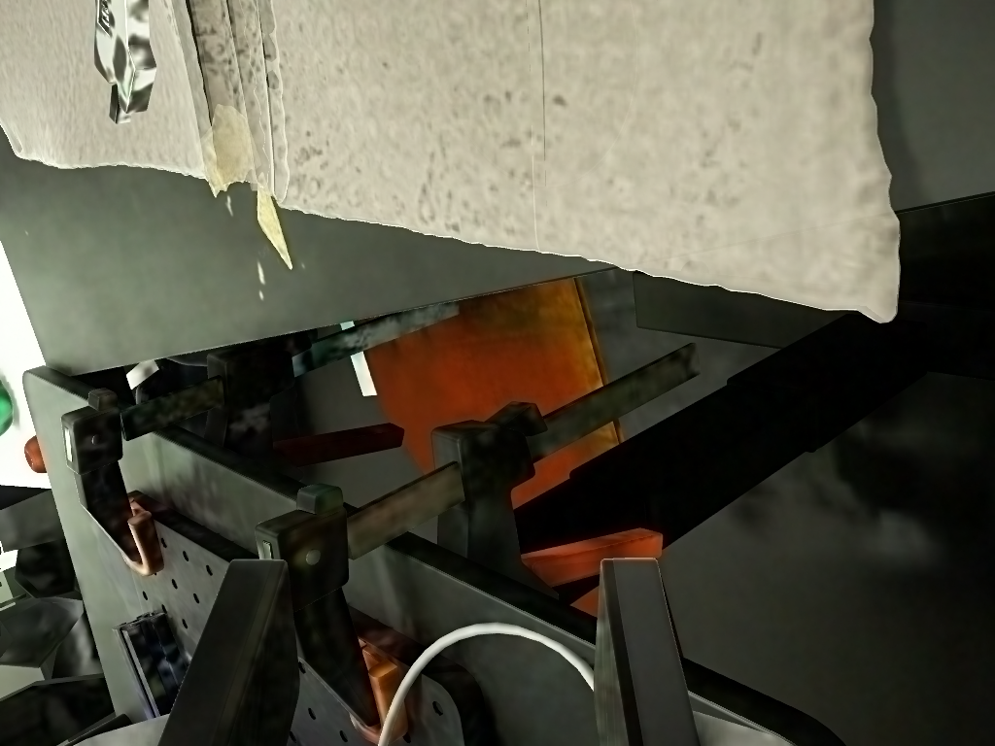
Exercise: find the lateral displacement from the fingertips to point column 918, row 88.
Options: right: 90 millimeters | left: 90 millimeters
right: 90 millimeters

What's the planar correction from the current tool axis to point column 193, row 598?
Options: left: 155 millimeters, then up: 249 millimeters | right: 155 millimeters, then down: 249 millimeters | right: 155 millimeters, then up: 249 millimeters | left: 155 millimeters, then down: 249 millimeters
left: 155 millimeters, then down: 249 millimeters

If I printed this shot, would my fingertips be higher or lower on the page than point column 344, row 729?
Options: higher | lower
higher

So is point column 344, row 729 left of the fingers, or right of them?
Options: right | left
left

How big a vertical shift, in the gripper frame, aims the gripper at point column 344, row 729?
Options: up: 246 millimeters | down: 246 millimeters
down: 246 millimeters

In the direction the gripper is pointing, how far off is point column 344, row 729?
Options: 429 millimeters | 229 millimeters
229 millimeters

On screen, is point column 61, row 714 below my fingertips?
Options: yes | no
yes

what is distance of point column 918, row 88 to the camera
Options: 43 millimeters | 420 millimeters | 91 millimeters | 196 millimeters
196 millimeters

